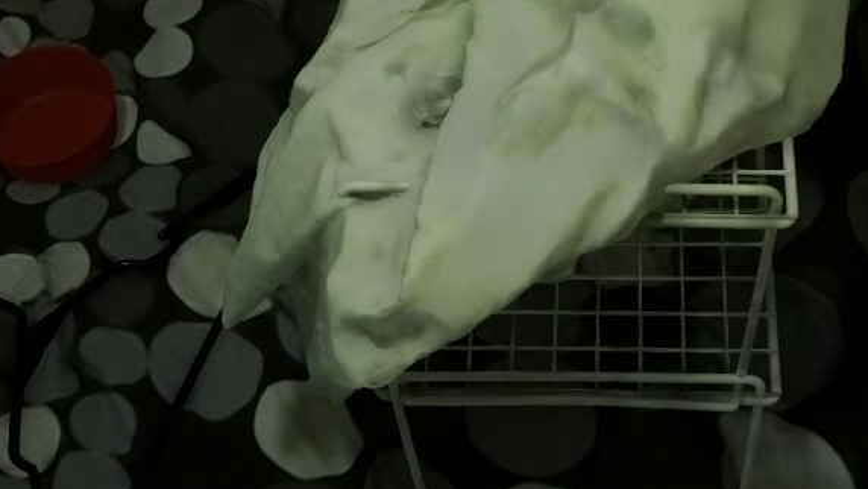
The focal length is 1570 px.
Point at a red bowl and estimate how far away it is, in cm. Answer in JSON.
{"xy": [47, 125], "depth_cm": 131.9}
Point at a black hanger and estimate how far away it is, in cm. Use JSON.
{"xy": [29, 356], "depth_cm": 114.6}
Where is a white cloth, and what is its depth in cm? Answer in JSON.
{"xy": [589, 32], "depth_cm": 80.2}
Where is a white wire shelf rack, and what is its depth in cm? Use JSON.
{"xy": [771, 319], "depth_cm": 98.7}
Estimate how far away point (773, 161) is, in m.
1.219
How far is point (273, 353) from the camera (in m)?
1.163
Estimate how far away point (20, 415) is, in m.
1.115
